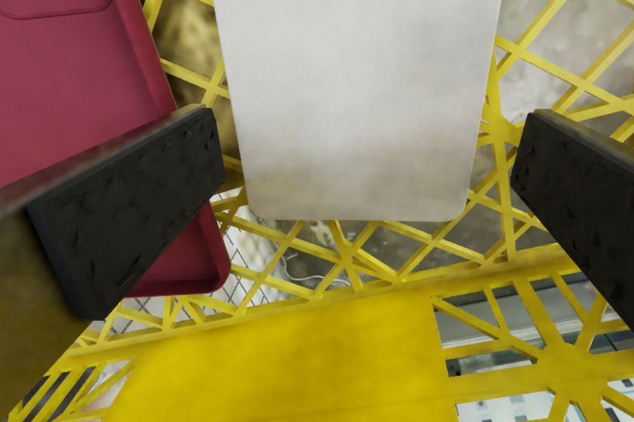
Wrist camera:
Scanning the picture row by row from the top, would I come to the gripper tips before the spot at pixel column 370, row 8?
no
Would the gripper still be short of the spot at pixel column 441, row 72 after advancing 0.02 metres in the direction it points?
no
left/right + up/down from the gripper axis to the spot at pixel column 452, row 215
0.029 metres right, 0.027 metres down
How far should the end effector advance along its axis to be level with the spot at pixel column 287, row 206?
0.006 metres
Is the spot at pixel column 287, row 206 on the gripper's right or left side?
left
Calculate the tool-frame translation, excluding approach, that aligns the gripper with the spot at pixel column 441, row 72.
0.020 metres right, 0.020 metres up
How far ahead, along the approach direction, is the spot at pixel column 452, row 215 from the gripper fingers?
0.007 metres
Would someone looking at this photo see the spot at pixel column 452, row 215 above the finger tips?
no
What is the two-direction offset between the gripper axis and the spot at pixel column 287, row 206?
0.027 metres left, 0.024 metres down
